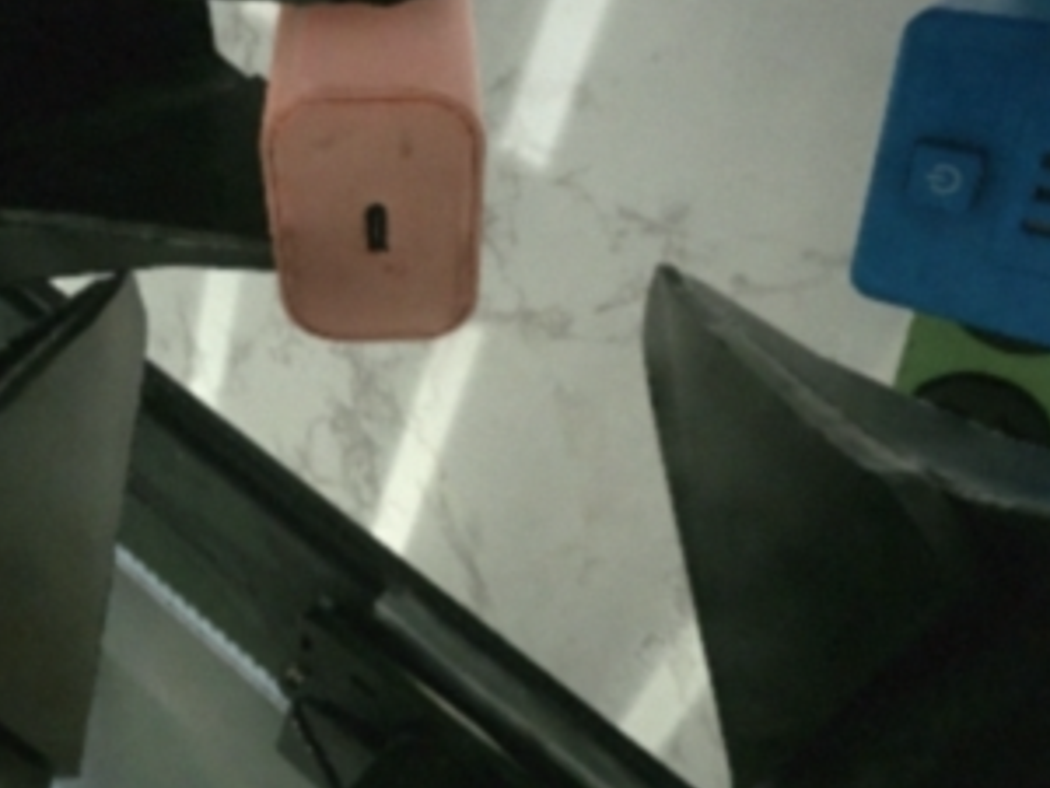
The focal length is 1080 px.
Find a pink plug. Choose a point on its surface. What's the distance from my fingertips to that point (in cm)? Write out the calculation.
Where the fingertips would meet: at (388, 265), depth ≈ 14.6 cm
Pink plug: at (344, 155), depth ≈ 13.3 cm
Forward = object depth - fingertip depth = 13.3 - 14.6 = -1.3 cm
Right of the fingertips ≈ -0.5 cm
Down from the fingertips ≈ -1.3 cm
Total distance = √(forward² + right² + down²) = √((-1.3)² + (-0.5)² + (-1.3)²) = 1.9 cm
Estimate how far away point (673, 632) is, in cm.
41.9
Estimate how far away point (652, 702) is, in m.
0.441
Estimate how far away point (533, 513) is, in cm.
43.7
